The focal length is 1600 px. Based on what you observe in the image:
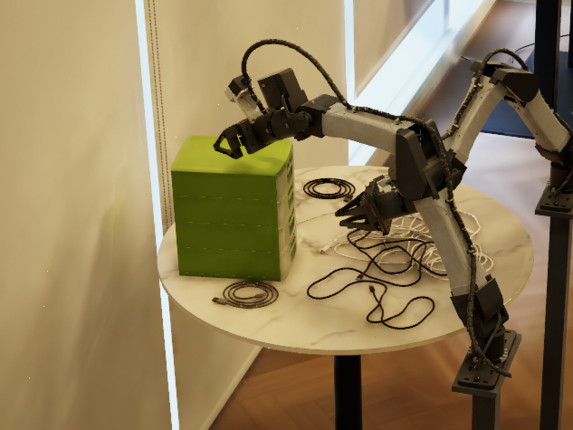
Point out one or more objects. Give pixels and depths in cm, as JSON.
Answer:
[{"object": "grey cable", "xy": [222, 301], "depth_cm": 323.0}, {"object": "long black cable", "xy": [348, 268], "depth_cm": 333.9}]

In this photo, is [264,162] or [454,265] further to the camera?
[264,162]

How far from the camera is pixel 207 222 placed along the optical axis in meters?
3.271

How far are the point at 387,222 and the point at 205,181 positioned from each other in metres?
0.388

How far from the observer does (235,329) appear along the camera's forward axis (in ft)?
10.327

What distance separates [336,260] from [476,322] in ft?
1.762

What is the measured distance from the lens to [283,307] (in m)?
3.217

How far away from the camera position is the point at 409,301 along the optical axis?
3.208 meters

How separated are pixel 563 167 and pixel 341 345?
0.765 m

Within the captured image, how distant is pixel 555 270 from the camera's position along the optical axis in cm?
365.9

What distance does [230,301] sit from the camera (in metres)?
3.237

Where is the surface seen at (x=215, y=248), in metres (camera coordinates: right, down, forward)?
(-0.146, 0.069, 3.297)

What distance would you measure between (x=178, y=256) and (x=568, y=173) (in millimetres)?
891

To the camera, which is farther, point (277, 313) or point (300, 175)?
point (300, 175)

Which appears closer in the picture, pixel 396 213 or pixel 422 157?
pixel 422 157

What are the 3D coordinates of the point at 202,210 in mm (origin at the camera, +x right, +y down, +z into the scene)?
(-171, -9, 3261)

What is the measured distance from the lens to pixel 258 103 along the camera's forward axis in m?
3.106

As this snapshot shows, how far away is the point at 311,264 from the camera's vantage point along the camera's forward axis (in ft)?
11.041
